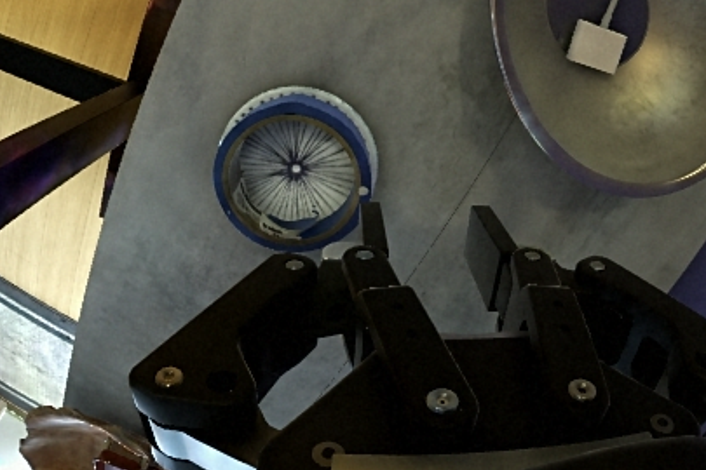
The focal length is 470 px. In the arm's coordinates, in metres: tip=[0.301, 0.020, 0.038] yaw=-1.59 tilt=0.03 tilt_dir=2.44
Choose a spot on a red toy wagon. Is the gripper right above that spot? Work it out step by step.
Red toy wagon: at (124, 467)
Spot straight below the gripper: (395, 132)
Error right in the image ~ -0.236 m
Error up in the image ~ -0.327 m
Image right, in the arm's axes = (cos(yaw), sin(yaw)) = (cos(-1.59), sin(-1.59)) = (-0.019, -1.000)
Image up, in the arm's axes = (-sin(yaw), cos(yaw)) = (1.000, -0.019)
Move = error right * image right + error up * image up = -0.236 * (-0.019, -1.000) + (-0.327) * (1.000, -0.019) = (-0.323, 0.242) m
Target = tip + move = (0.301, 0.020) + (-0.323, 0.242) = (-0.022, 0.262) m
Distance to move = sqrt((-0.323)**2 + 0.242**2) = 0.404 m
Lined up (within 0.02 m)? 0.404 >= 0.02, so no
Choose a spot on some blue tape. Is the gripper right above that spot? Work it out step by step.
Blue tape: at (260, 223)
Spot straight below the gripper: (395, 132)
Error right in the image ~ -0.082 m
Error up in the image ~ -0.052 m
Image right, in the arm's axes = (cos(yaw), sin(yaw)) = (cos(-1.59), sin(-1.59)) = (-0.019, -1.000)
Image up, in the arm's axes = (-sin(yaw), cos(yaw)) = (1.000, -0.019)
Move = error right * image right + error up * image up = -0.082 * (-0.019, -1.000) + (-0.052) * (1.000, -0.019) = (-0.050, 0.083) m
Target = tip + move = (0.301, 0.020) + (-0.050, 0.083) = (0.251, 0.103) m
Distance to move = sqrt((-0.050)**2 + 0.083**2) = 0.097 m
Lined up (within 0.02 m)? 0.097 >= 0.02, so no
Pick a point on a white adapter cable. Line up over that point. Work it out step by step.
White adapter cable: at (604, 44)
Spot straight below the gripper: (395, 132)
Error right in the image ~ 0.129 m
Error up in the image ~ 0.068 m
Image right, in the arm's axes = (cos(yaw), sin(yaw)) = (cos(-1.59), sin(-1.59)) = (-0.019, -1.000)
Image up, in the arm's axes = (-sin(yaw), cos(yaw)) = (1.000, -0.019)
Move = error right * image right + error up * image up = 0.129 * (-0.019, -1.000) + 0.068 * (1.000, -0.019) = (0.066, -0.130) m
Target = tip + move = (0.301, 0.020) + (0.066, -0.130) = (0.367, -0.110) m
Distance to move = sqrt(0.066**2 + (-0.130)**2) = 0.146 m
Lined up before moving (within 0.02 m)? 0.146 >= 0.02, so no
